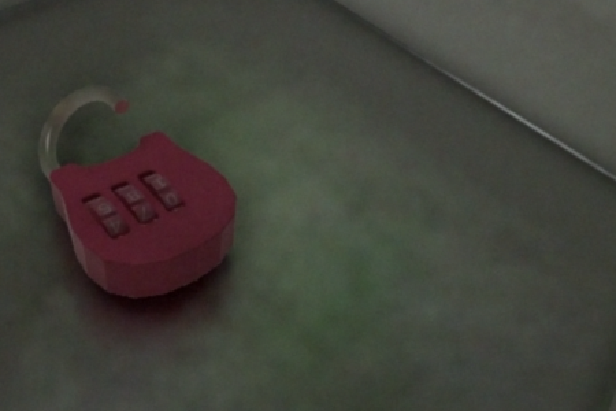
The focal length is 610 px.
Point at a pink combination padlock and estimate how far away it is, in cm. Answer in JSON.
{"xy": [127, 240], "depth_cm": 11.0}
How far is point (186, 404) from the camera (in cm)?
10.6
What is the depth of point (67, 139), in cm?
13.9
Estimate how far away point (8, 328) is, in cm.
10.8
